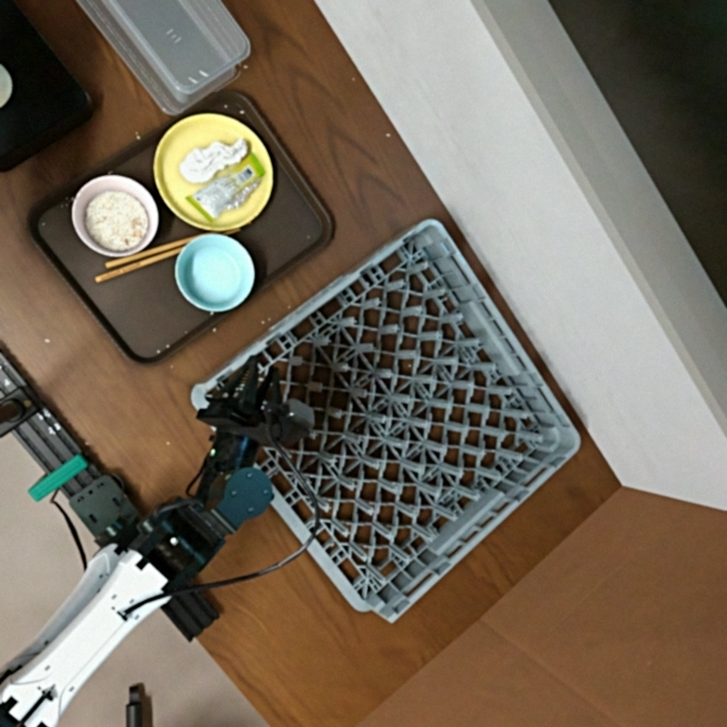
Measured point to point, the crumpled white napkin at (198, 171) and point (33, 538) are 1147 millimetres apart.
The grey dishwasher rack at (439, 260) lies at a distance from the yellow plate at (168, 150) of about 488 millimetres.
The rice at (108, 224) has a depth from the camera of 1006 millimetres.
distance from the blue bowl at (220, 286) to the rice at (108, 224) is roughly 190 millimetres
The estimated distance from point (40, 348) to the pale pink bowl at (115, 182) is 277 millimetres.
